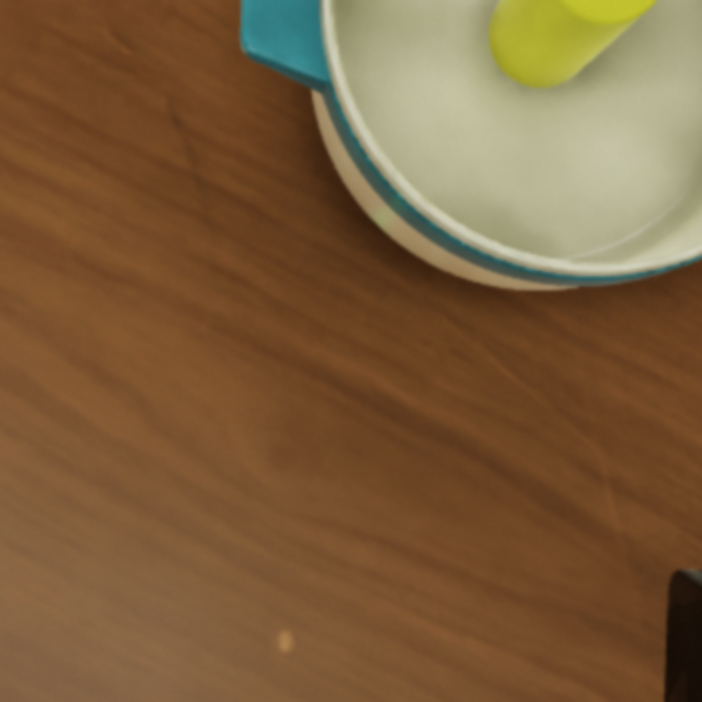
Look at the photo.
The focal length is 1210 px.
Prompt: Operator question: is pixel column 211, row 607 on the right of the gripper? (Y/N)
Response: N

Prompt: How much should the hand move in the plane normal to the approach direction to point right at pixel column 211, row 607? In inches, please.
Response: Shift 0.6 inches to the left and 1.8 inches down.

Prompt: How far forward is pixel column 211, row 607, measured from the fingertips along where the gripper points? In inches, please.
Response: 6.3 inches in the pointing direction.

